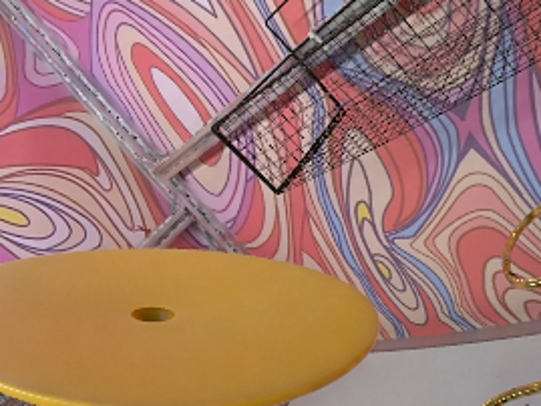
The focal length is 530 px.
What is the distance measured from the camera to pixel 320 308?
0.288 ft

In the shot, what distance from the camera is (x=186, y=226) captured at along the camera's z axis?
893mm

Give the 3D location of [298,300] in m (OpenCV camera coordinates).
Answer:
(0.005, 0.017, 0.093)

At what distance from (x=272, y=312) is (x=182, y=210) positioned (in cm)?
82.2

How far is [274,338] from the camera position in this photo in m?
0.075

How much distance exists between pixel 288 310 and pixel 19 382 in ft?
0.156

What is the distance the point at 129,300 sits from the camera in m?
0.092

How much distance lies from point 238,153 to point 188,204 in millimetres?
449

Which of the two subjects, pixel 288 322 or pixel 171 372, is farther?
pixel 288 322

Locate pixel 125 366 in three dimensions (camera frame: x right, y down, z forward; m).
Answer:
(-0.017, 0.021, 0.062)

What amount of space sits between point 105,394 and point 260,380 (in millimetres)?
18

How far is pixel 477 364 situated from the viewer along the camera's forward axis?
64.2 centimetres

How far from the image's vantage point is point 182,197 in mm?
901

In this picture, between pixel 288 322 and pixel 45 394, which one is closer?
pixel 45 394

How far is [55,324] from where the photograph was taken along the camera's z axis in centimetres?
7.4

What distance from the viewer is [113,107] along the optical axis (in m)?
0.873
